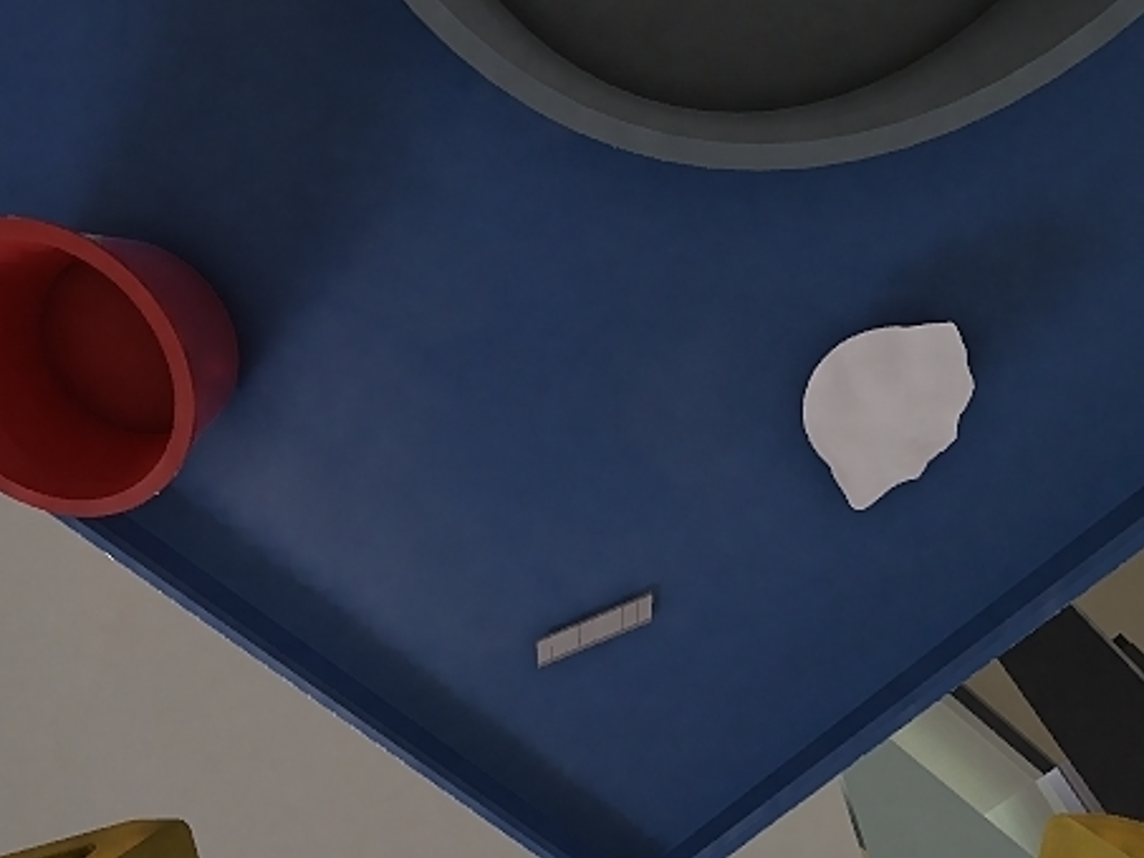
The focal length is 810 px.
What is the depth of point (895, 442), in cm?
19.9
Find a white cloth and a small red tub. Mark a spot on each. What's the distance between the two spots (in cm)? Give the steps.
White cloth: pixel (890, 430), depth ≈ 20.0 cm
Small red tub: pixel (26, 397), depth ≈ 22.0 cm
Gap in the image plane ≈ 22.6 cm
Depth gap = 22.0 − 20.0 = 2.0 cm
Total distance = √(gap in the image plane² + depth gap²) = √(22.6² + 2.0²) = 22.7 cm
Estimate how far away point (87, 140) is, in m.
0.210
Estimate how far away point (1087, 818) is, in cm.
8.2
